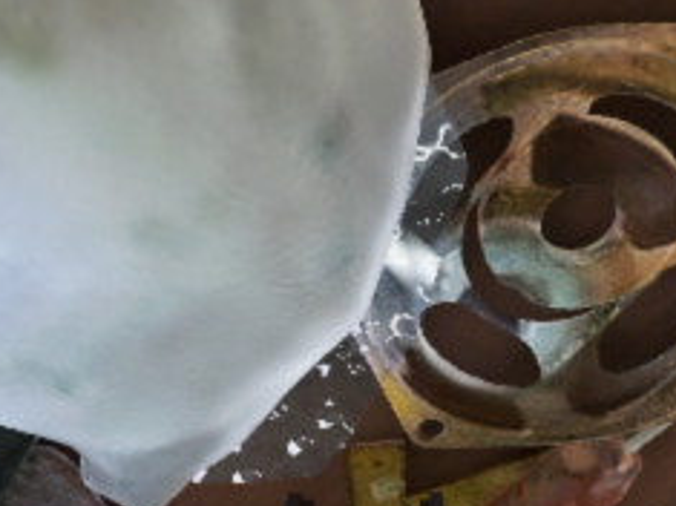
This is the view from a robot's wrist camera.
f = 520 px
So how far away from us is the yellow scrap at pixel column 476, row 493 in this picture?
The depth at the yellow scrap at pixel column 476, row 493 is 131 mm.
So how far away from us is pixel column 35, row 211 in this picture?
The depth at pixel column 35, row 211 is 59 mm.
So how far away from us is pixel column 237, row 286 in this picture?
The depth at pixel column 237, row 286 is 63 mm.
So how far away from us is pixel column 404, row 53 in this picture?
The depth at pixel column 404, row 53 is 62 mm.
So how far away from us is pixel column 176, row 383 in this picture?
The depth at pixel column 176, row 383 is 74 mm.
